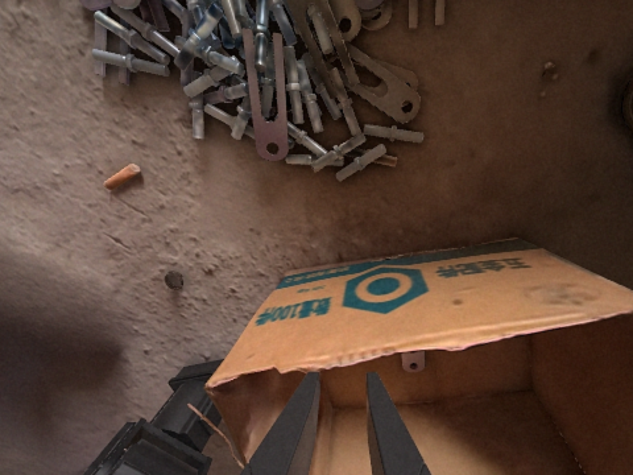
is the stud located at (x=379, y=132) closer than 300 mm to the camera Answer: yes
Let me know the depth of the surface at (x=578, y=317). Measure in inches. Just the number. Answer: 4.0
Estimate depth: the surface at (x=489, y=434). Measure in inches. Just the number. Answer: 9.4
